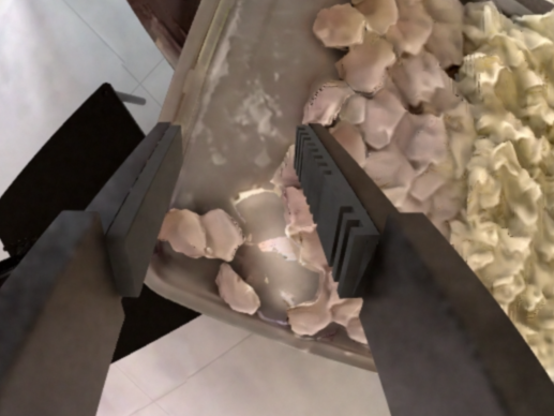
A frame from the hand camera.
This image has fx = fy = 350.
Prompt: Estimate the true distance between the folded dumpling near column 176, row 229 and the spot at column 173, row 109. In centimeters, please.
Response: Approximately 7.1 cm.

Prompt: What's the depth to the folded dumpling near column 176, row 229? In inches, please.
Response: Approximately 8.0 in.

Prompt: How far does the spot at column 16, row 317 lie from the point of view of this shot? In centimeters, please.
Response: Approximately 2.4 cm.

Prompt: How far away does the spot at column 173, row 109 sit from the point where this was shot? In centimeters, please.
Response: Approximately 19.1 cm.

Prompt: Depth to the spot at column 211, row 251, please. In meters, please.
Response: Approximately 0.198 m.

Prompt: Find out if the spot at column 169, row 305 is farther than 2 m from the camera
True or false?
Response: False.

